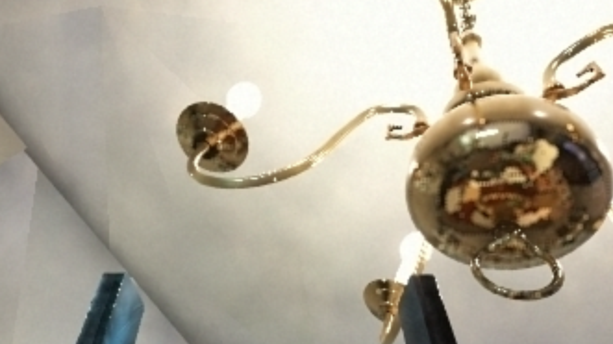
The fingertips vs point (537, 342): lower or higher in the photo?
Higher.
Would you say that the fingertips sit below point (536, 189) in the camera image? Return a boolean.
True.
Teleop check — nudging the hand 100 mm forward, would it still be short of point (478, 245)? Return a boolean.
False
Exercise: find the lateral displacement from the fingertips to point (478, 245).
127 mm to the right.
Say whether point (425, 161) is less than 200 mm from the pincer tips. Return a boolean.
True
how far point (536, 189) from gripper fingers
163 mm.
